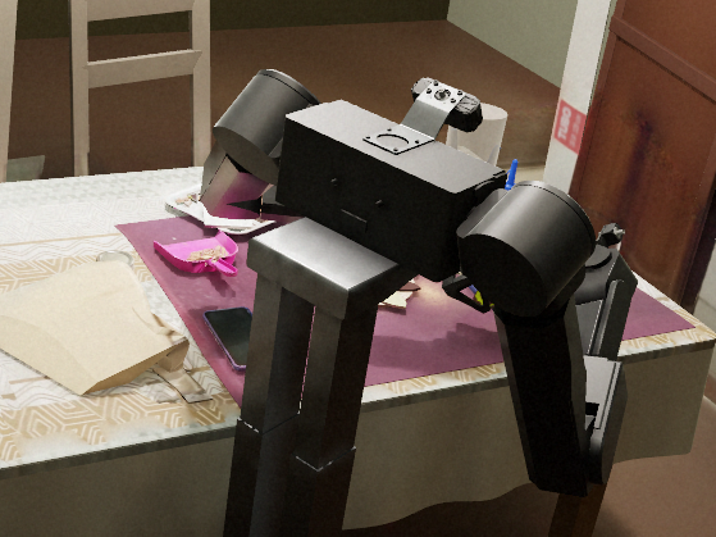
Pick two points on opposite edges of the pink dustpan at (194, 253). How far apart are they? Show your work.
Physical size ≈ 13.5 cm
Edges: (160, 253), (235, 253)
Apparent size = 235 − 160 = 75 px
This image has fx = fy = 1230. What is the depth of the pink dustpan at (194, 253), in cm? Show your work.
Depth = focal length × physical size / apparent size = 1230 × 13.5 / 75 = 221.4 cm
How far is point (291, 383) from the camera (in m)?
1.57
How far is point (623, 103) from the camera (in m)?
3.80
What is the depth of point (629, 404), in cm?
213.7
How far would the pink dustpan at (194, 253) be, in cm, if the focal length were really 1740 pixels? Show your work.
Depth = focal length × physical size / apparent size = 1740 × 13.5 / 75 = 313.2 cm
